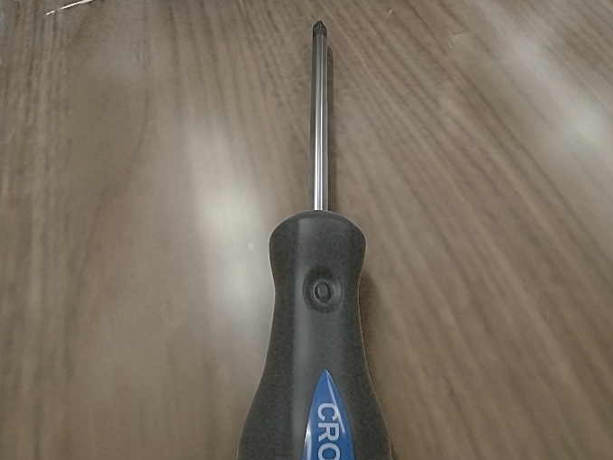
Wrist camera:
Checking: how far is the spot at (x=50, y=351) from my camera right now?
The distance between the camera and the spot at (x=50, y=351) comes out to 11.3cm.
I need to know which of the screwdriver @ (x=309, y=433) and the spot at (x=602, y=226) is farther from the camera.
Between the screwdriver @ (x=309, y=433) and the spot at (x=602, y=226), the greater distance from the camera belongs to the spot at (x=602, y=226).
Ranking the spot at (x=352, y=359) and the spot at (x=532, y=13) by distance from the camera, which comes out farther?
For the spot at (x=352, y=359) versus the spot at (x=532, y=13), the deeper object is the spot at (x=532, y=13).
